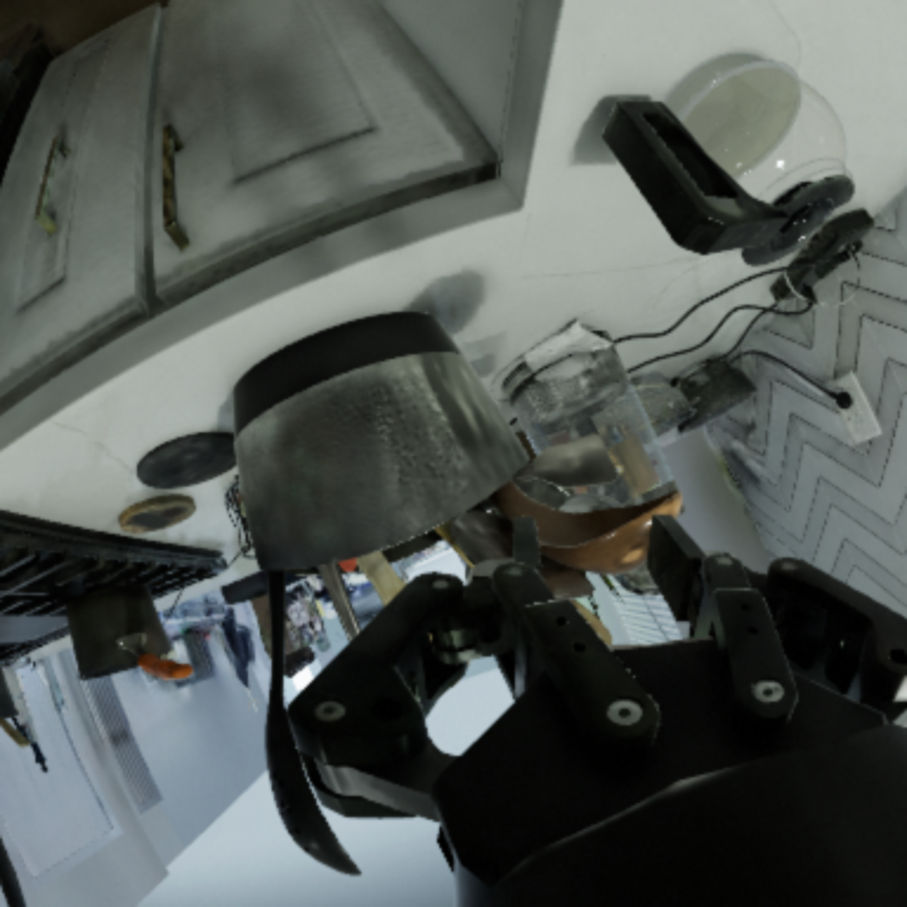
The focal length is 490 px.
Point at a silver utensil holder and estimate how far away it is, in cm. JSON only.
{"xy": [397, 397], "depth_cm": 31.0}
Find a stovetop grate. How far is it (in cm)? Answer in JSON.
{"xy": [24, 553], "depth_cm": 31.8}
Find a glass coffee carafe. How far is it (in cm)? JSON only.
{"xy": [747, 161], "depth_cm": 19.8}
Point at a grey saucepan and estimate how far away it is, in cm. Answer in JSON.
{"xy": [102, 622], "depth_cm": 49.8}
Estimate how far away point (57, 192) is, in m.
0.313
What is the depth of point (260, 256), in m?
0.312
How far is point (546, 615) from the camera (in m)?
0.095
